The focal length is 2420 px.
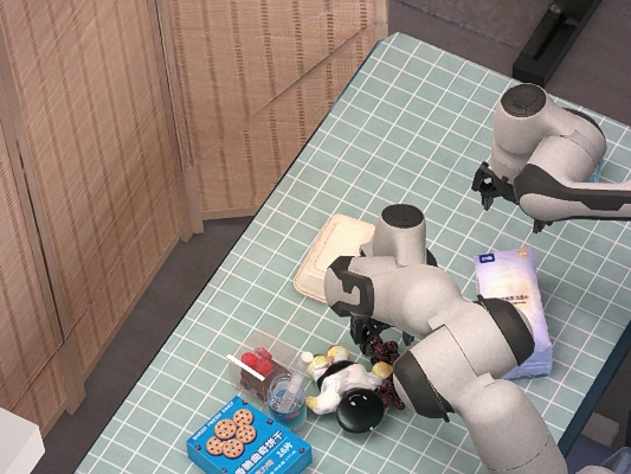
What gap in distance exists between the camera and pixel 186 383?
4.218 meters

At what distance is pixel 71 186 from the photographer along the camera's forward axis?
4625mm

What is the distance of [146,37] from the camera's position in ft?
15.362

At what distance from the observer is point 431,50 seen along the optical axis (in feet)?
15.119

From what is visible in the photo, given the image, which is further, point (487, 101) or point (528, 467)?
point (487, 101)

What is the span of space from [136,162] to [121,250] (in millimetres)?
210

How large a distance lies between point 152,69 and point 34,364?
0.630 m

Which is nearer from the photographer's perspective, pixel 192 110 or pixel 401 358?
pixel 401 358

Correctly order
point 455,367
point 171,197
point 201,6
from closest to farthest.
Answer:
point 455,367
point 201,6
point 171,197

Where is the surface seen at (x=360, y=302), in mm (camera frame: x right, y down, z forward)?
(70, 102, 3753)

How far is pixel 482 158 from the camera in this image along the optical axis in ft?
14.644

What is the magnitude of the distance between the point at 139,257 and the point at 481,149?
0.940 metres

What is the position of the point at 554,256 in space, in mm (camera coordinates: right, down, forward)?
(429, 35, 4336)

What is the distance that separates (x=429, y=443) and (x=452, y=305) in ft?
2.002

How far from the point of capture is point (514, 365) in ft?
11.647

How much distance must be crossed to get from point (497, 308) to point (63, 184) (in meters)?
1.300

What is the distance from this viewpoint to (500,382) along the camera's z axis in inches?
138.33

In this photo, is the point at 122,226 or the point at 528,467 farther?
the point at 122,226

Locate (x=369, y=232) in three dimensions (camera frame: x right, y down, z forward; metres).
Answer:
(0.097, -0.007, 4.315)

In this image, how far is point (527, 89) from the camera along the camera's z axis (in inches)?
147.19

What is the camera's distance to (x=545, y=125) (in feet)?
12.219

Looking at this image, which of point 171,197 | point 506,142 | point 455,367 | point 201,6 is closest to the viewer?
point 455,367

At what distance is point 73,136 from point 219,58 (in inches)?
16.48
